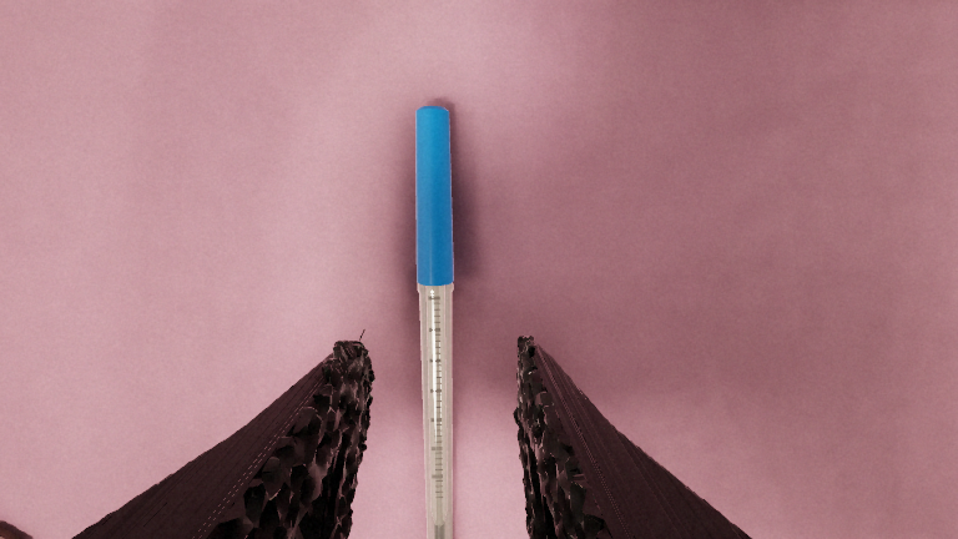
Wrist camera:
teleop check: sideways distance from claw to the spot at column 686, row 393 (meters)? Positive means left.
=> -0.065
Looking at the image, is the spot at column 24, row 196 situated on the gripper's left or right?
=> left
How far apart sideways are the gripper tips and the spot at column 720, row 313, and in what direction (meters)? Positive means left.
=> -0.072
Gripper pointing at the stick thermometer near column 435, row 374 with under 0.03 metres of offset from its axis? Reply YES or NO.
=> YES
Tell me whether the jaws would still fall short of the spot at column 24, row 196 once pushed 0.02 metres along their axis. Reply YES or NO.
=> YES
